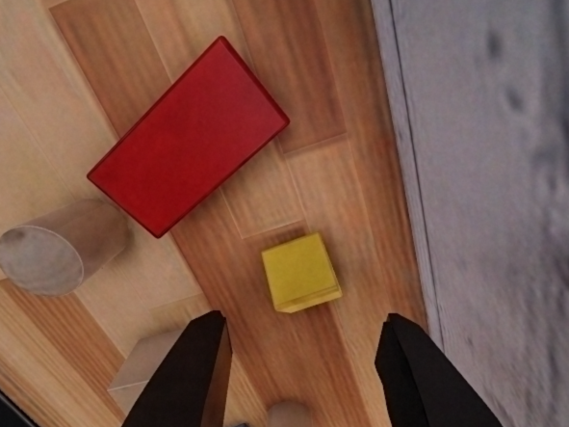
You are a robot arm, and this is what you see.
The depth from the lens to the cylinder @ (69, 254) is 9.1 centimetres.
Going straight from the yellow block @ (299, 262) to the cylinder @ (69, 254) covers 8.5 centimetres.
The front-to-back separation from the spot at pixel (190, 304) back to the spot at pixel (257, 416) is 3.2 centimetres.
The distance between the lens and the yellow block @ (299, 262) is 11.8 centimetres.
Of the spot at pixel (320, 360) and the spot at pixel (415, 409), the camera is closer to the spot at pixel (415, 409).
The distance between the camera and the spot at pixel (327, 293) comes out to 11.1 centimetres.
